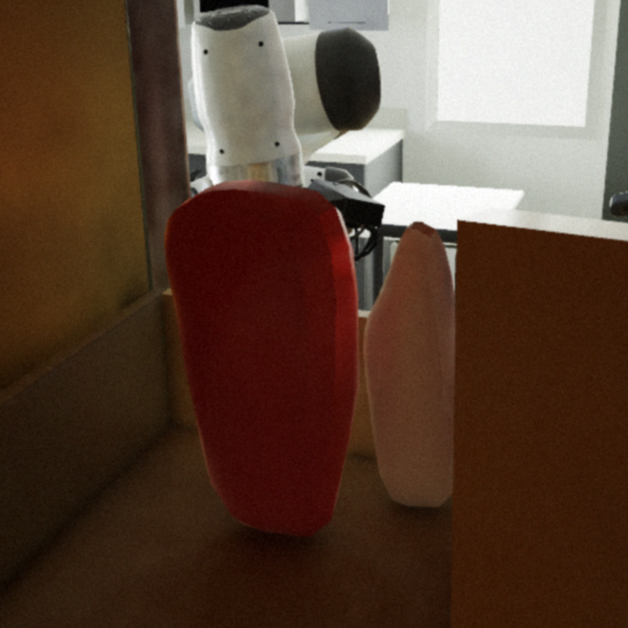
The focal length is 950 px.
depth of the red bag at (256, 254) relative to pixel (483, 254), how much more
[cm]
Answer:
About 8.3cm.
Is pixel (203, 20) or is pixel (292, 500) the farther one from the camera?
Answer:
Pixel (203, 20).
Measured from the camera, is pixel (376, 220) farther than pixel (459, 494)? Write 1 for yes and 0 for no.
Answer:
1
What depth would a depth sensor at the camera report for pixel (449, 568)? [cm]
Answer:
About 46.5cm.
